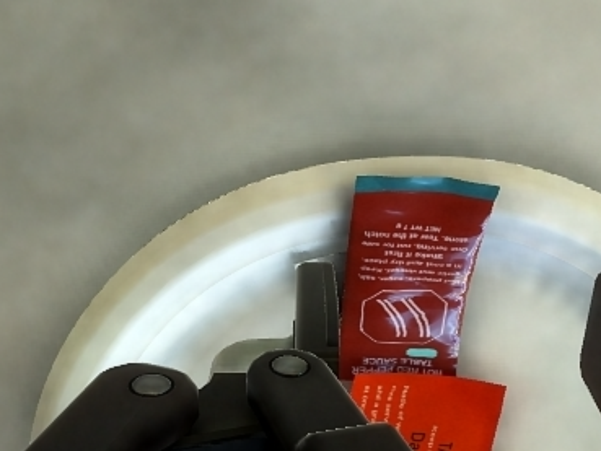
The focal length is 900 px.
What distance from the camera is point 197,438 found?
0.116m

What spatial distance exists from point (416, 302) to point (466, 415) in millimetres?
48

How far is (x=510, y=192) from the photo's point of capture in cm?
23.2

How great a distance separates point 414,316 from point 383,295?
0.013 m

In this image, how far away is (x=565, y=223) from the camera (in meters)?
0.235

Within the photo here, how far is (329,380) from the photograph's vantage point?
0.119 m

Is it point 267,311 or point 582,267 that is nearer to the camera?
point 582,267

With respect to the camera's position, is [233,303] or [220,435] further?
[233,303]

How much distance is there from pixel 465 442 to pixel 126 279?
0.379 ft

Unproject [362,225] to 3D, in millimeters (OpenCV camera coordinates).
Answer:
(16, 0, 230)

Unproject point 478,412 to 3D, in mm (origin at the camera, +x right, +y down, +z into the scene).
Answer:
(54, 57, 271)

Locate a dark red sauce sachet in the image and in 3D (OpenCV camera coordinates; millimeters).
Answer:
[398, 225], at (25, 0, 230)

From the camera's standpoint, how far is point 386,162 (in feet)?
0.762

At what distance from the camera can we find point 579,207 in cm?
23.4

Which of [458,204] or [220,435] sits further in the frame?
[458,204]

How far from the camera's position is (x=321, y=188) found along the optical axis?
0.761 feet

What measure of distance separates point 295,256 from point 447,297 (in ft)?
0.142

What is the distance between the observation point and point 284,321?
10.57 inches
